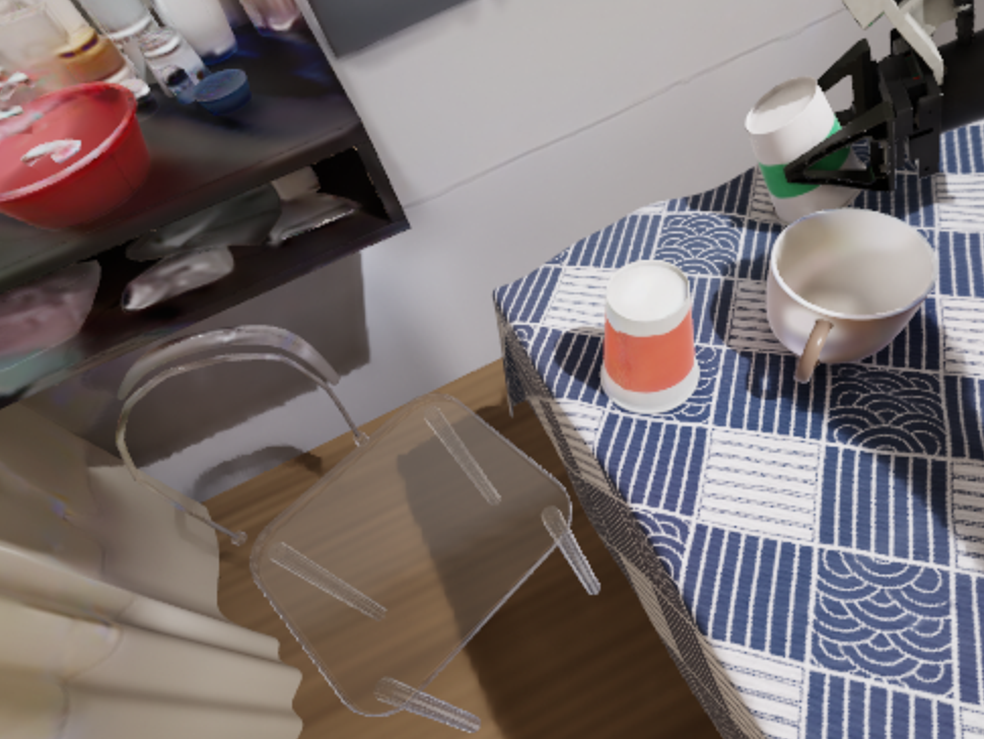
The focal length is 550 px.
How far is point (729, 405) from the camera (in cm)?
41.4
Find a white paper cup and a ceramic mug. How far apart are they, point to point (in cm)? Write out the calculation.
White paper cup: at (798, 100), depth ≈ 41.9 cm
Ceramic mug: at (847, 256), depth ≈ 42.8 cm
Gap in the image plane ≈ 12.2 cm
Depth gap = 42.8 − 41.9 = 0.9 cm
Total distance = √(gap in the image plane² + depth gap²) = √(12.2² + 0.9²) = 12.2 cm
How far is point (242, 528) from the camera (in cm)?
129.2
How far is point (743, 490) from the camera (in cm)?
37.8
